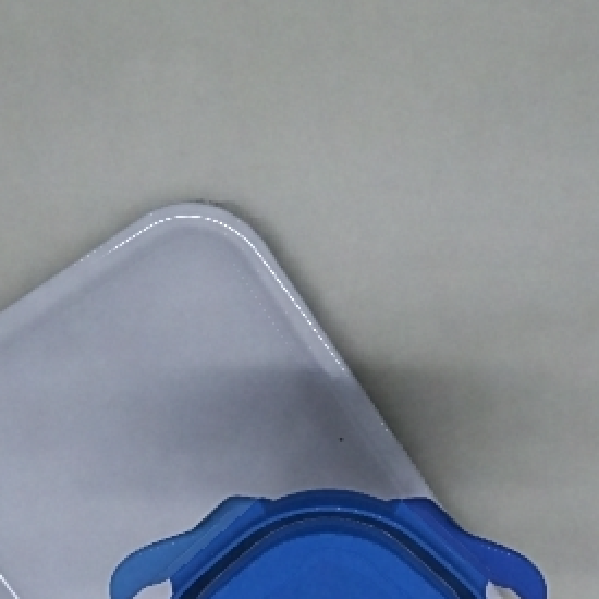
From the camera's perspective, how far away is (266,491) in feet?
0.656

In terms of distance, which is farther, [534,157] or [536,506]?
[536,506]

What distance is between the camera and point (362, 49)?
15.4cm

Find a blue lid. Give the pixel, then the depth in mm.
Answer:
[336,591], 124 mm

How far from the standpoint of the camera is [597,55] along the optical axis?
0.146 meters

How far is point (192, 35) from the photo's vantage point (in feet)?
0.519

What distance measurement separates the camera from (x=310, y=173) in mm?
166

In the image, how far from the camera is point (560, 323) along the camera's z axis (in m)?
0.172

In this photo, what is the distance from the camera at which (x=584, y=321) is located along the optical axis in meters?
0.171

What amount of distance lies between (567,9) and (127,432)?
0.759 ft

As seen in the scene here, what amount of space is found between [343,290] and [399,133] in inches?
2.46

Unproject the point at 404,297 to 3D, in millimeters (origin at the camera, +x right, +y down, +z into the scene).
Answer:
(42, -2, 175)

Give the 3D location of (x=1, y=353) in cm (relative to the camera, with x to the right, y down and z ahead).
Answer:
(-11.5, 2.0, 19.0)

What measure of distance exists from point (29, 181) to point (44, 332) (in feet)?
0.190

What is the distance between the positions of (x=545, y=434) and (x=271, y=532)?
128mm

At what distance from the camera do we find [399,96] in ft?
0.513

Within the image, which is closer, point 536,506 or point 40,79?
point 40,79

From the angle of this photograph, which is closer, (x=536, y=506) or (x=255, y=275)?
(x=255, y=275)
